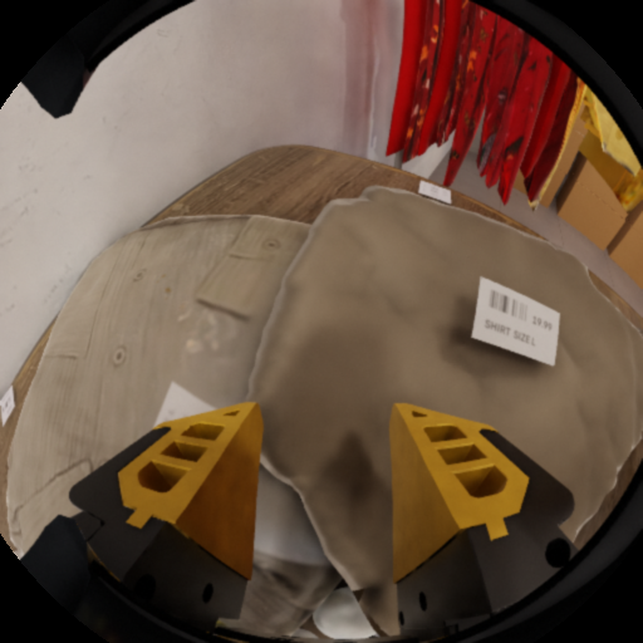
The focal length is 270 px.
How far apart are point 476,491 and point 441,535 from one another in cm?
2.2

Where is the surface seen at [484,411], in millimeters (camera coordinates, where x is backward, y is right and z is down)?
(-122, 90, 50)

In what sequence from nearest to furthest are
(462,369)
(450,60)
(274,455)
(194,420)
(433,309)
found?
(194,420)
(274,455)
(462,369)
(433,309)
(450,60)

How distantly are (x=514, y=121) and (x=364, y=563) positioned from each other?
1.800ft

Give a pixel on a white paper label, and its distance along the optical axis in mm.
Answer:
(431, 189), 267 mm

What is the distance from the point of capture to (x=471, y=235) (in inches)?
7.43

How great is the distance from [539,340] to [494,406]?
0.155 feet

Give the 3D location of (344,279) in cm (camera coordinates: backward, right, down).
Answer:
(-16.4, 1.4, -2.6)

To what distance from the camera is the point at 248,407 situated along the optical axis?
3.30 inches

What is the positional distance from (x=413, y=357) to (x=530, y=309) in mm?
78

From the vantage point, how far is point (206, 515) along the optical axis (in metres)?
0.04

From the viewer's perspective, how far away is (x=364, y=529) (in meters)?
0.09

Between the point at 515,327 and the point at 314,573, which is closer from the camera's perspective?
the point at 314,573

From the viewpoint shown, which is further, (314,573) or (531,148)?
(531,148)

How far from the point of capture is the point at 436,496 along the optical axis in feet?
0.13

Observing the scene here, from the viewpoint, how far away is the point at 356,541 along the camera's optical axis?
0.09 m

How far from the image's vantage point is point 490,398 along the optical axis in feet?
0.41

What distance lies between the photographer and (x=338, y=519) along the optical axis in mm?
93
